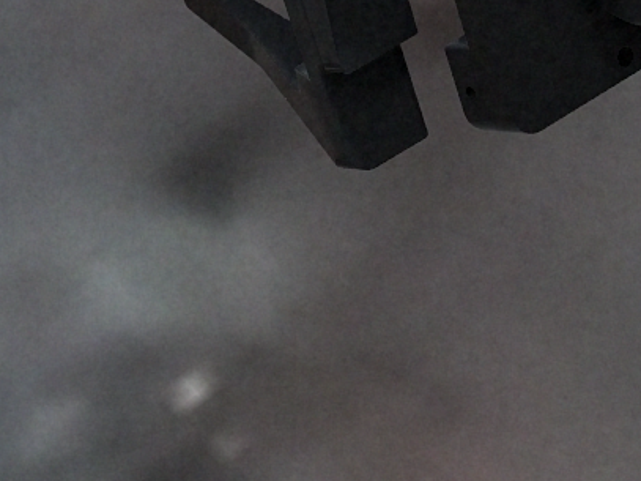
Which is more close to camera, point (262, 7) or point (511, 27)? point (511, 27)
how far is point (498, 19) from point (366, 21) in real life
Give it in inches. 1.0
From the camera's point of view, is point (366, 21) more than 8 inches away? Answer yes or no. yes
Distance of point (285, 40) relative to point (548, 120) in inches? 2.5
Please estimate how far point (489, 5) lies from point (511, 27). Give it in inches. 0.3
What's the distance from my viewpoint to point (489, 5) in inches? 13.2
